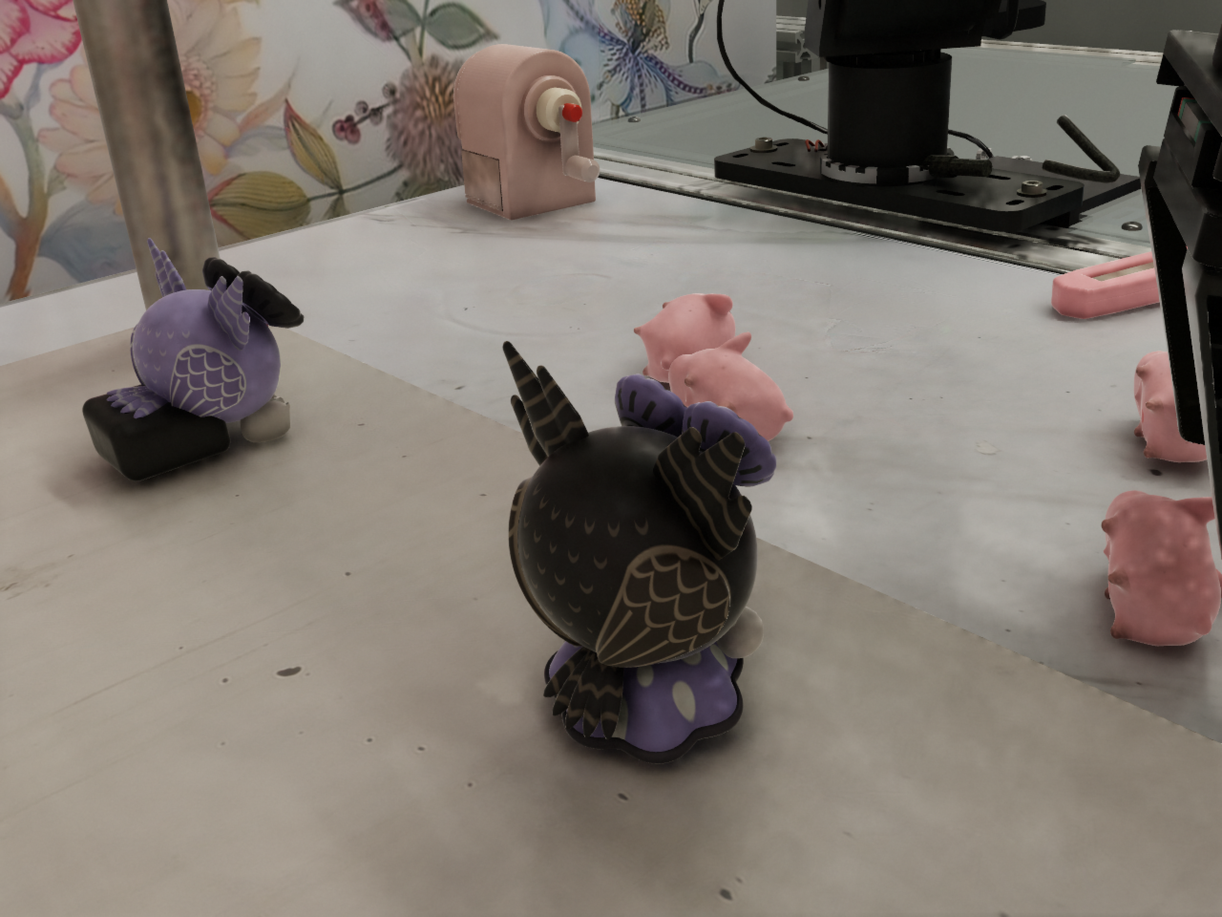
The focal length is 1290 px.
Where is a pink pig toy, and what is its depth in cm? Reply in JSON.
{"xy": [1167, 603], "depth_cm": 31.0}
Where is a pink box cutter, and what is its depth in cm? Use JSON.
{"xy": [1125, 278], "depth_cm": 52.9}
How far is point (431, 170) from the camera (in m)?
0.872
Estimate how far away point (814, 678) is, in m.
0.209
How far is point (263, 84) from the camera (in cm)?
77.6
